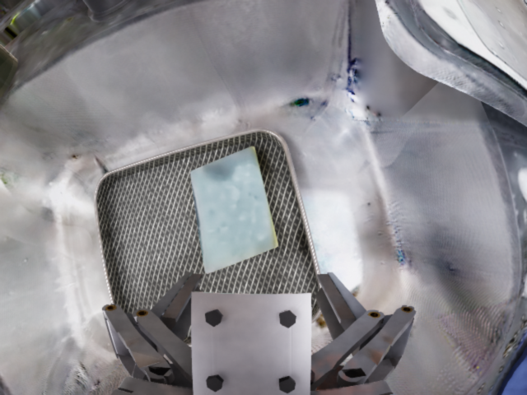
| fingertip-to-spot at pixel (x=101, y=235) distance | 21.5 cm |
| the spot at pixel (x=65, y=164) alignment move from the gripper's centerline | Left by 26.6 cm, then up by 10.0 cm |
| fingertip distance (the spot at pixel (x=124, y=185)) | 22.6 cm |
| sensor-to-spot at pixel (x=65, y=164) distance | 27.0 cm |
